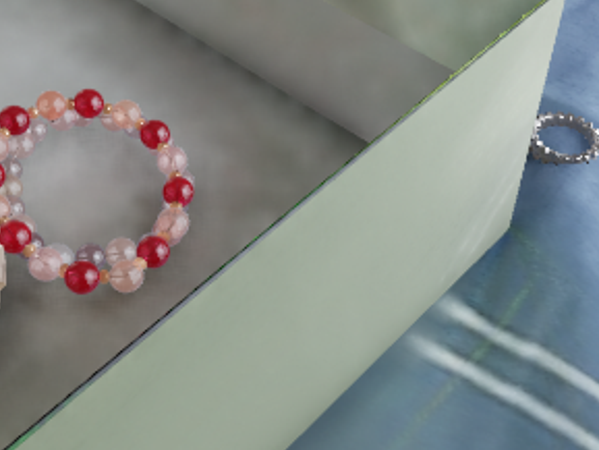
Camera distance of the sparkly silver ring at pixel (548,152)? [inches] Format: JSON -> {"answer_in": 10.7}
I'd like the distance from the camera to point (77,312). [inches] Format: JSON -> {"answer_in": 9.0}
Please report the distance between the lens and point (345,79). [inches] Format: JSON -> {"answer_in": 10.5}
From the camera's point of view, is point (365,187) or point (260,108) farther away? Format: JSON -> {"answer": "point (260,108)"}
Is it point (216,397) or point (531,278) that's farther from the camera? Format: JSON -> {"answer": "point (531,278)"}
